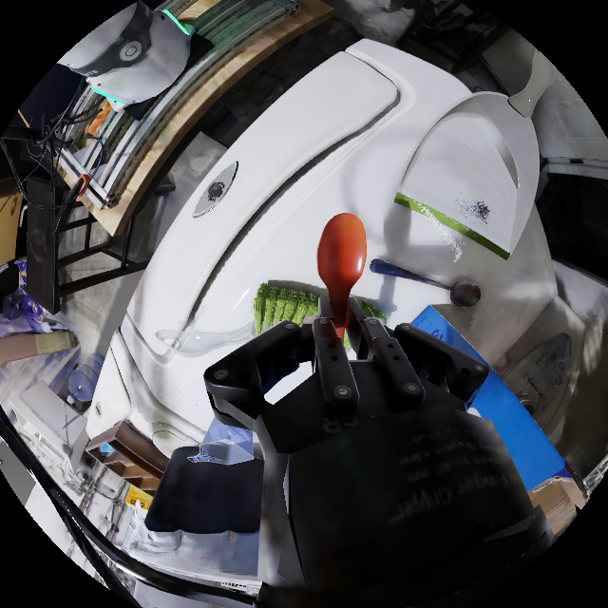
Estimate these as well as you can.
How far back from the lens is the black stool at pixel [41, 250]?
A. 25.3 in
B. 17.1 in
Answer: B
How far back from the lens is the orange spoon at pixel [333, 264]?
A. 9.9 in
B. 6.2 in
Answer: B
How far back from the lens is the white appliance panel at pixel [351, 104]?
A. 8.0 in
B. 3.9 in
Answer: A
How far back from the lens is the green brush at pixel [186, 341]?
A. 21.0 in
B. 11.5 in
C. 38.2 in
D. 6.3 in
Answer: B
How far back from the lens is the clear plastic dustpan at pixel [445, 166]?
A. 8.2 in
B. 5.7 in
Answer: A
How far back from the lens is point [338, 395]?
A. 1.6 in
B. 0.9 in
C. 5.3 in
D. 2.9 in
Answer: D
